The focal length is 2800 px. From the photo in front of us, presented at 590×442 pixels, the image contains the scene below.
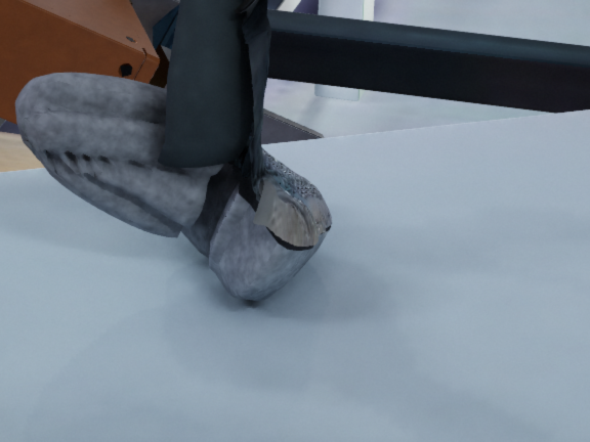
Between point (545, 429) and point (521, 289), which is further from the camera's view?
point (521, 289)

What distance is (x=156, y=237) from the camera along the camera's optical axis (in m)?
0.82

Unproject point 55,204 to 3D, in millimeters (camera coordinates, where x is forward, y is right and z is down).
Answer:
(835, -71, -5)

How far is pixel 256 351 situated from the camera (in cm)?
75.6

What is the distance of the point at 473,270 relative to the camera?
2.634 feet

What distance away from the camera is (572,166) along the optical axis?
869 mm

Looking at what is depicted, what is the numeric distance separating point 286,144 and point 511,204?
0.259ft

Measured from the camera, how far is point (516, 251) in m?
0.81

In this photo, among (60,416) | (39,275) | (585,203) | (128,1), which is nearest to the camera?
(60,416)

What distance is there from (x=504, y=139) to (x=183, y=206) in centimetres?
15.1

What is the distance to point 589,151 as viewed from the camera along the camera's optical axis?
2.883ft

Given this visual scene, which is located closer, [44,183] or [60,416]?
[60,416]

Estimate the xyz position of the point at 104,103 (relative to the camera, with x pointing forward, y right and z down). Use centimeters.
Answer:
(76.3, -5.2, -3.2)

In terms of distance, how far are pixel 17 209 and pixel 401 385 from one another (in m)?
0.15

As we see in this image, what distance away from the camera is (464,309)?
781 millimetres

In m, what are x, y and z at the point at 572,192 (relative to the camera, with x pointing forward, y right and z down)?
(0.852, 0.084, -0.009)

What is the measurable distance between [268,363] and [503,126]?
177 mm

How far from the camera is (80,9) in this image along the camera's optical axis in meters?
1.01

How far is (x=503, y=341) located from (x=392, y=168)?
11.5 centimetres

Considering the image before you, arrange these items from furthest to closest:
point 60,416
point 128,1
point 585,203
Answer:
point 128,1 > point 585,203 > point 60,416

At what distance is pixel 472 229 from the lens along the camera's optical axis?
32.56 inches

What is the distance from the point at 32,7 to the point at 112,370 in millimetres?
273

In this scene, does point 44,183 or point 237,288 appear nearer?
point 237,288
